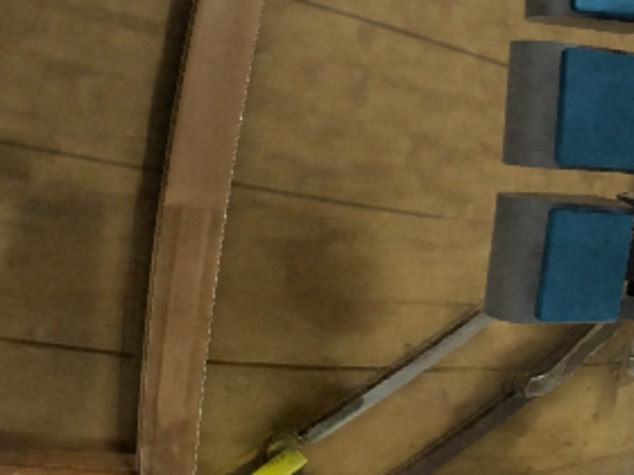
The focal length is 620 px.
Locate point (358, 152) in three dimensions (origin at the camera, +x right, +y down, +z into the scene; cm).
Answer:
(2.6, -5.2, 37.8)

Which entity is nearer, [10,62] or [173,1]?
[10,62]

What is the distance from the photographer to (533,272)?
0.112 meters

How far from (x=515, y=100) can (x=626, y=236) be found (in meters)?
0.034

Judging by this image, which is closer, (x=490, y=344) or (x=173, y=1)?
(x=173, y=1)

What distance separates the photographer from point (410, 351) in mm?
433

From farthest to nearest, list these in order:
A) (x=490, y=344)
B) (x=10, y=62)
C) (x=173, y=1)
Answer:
(x=490, y=344), (x=173, y=1), (x=10, y=62)

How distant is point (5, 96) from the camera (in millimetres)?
297

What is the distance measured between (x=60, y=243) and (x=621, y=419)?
1.759ft

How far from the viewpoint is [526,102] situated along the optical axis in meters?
0.109

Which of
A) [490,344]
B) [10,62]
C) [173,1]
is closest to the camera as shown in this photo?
[10,62]

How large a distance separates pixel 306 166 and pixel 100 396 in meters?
0.192

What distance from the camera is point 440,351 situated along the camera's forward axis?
42.6 centimetres

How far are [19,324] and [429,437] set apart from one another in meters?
0.308

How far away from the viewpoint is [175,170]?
12.27 inches

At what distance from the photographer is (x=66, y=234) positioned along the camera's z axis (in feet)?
1.079

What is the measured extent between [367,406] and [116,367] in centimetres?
16.9

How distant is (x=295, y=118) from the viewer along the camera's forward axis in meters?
0.358

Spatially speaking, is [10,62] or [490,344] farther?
[490,344]

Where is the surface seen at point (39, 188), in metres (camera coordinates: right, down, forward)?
(-0.153, -0.023, 0.317)

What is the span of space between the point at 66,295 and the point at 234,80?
0.156m

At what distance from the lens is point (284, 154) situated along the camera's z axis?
36.2cm

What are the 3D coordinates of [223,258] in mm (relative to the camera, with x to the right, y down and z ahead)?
(-56, 13, 366)
